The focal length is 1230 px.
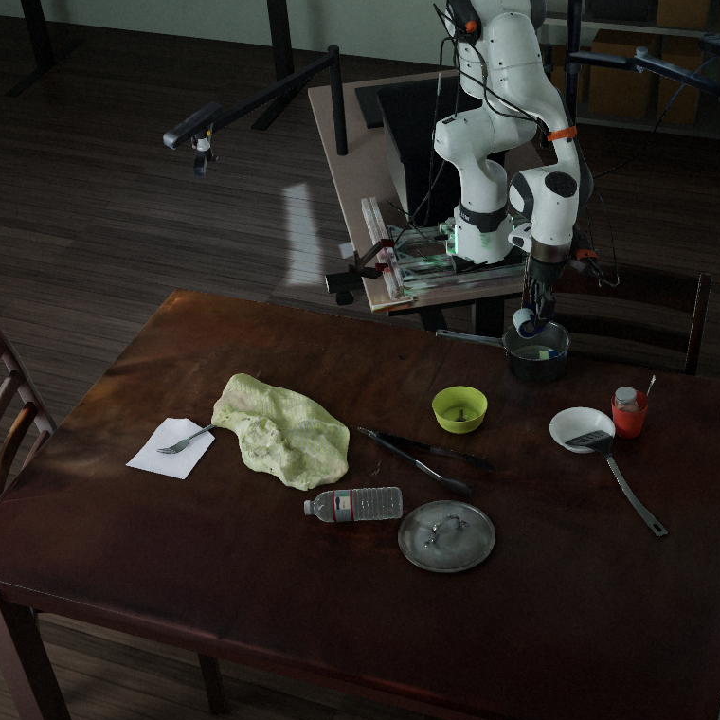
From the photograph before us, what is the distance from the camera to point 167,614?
91.98 inches

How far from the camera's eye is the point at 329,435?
2.673m

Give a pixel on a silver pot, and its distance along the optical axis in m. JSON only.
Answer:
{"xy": [520, 355], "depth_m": 2.856}

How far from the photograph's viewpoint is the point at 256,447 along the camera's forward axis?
2591 millimetres

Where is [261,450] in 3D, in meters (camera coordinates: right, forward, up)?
(-0.206, 2.580, -0.191)

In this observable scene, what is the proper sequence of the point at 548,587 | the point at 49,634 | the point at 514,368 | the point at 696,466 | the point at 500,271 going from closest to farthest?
the point at 548,587 < the point at 696,466 < the point at 514,368 < the point at 500,271 < the point at 49,634

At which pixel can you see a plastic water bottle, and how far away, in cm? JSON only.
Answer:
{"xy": [340, 502], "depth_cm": 245.2}

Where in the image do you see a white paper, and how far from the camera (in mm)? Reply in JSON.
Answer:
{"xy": [178, 466], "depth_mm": 2651}

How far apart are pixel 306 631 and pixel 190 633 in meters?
0.219

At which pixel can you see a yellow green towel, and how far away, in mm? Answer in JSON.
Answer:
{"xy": [277, 423], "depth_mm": 2720}

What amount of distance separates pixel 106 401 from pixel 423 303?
31.84 inches

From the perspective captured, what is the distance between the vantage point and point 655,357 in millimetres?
3995

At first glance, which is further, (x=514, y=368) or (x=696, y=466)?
(x=514, y=368)

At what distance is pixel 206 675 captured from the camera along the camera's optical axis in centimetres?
294.7

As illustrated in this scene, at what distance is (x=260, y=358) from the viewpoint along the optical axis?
2926mm

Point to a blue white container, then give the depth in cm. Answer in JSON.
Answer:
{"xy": [526, 313], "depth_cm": 272.1}

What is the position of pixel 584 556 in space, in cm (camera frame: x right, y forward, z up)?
(43.4, 237.4, -38.1)

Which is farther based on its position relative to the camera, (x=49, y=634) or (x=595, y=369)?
(x=49, y=634)

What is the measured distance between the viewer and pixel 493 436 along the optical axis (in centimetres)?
265.7

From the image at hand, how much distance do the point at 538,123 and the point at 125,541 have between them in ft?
3.998

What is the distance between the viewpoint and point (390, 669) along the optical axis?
86.64 inches

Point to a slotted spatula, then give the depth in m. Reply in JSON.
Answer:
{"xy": [604, 445], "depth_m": 2.535}

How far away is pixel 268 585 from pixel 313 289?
2.158 meters
